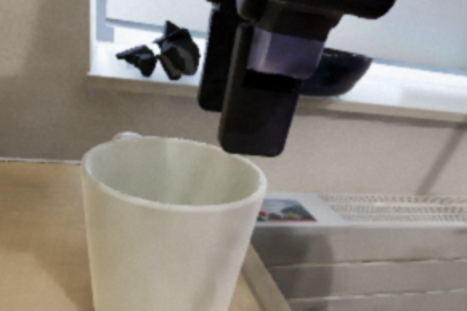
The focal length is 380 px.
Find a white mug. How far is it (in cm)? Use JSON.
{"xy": [175, 254], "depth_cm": 16.1}
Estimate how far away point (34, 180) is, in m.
0.373
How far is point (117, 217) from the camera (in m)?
0.157
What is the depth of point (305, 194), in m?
0.663
